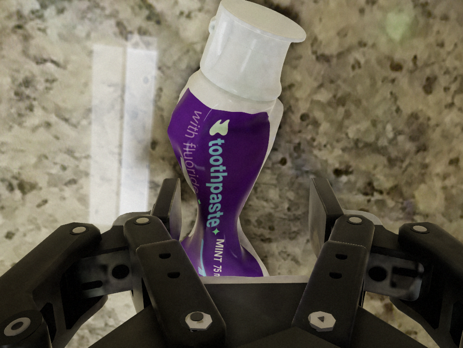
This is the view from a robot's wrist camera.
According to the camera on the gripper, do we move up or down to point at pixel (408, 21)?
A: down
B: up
B
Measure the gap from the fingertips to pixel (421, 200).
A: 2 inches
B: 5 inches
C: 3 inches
C
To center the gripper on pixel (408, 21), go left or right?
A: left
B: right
B
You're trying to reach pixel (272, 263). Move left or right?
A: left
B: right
B
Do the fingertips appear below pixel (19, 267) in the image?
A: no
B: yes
A
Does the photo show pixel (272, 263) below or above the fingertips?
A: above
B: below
B
